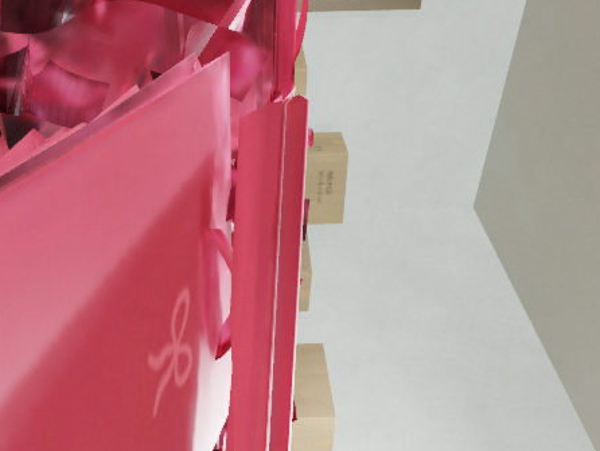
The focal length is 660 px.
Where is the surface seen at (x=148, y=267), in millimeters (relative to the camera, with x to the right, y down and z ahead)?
(-38, 10, 162)

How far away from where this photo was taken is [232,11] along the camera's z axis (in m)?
0.25

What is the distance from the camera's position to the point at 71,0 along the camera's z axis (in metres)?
0.20

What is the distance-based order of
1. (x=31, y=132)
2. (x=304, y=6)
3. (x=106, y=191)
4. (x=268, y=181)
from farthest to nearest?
1. (x=304, y=6)
2. (x=31, y=132)
3. (x=106, y=191)
4. (x=268, y=181)

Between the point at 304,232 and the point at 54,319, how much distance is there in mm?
252

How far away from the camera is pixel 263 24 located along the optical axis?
0.888ft

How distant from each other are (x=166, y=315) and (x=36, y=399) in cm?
6.3

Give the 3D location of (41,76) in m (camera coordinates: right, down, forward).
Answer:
(-0.083, -0.047, 0.210)

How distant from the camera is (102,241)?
5.36 inches

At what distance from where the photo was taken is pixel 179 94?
0.17m

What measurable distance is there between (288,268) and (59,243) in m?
0.06

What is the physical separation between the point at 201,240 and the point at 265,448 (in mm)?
123

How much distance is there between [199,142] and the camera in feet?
0.63

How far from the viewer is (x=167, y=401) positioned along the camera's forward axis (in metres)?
0.18

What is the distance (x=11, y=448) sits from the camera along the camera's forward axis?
0.357 feet

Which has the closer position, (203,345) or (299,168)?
(299,168)

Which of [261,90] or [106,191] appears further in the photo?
[261,90]
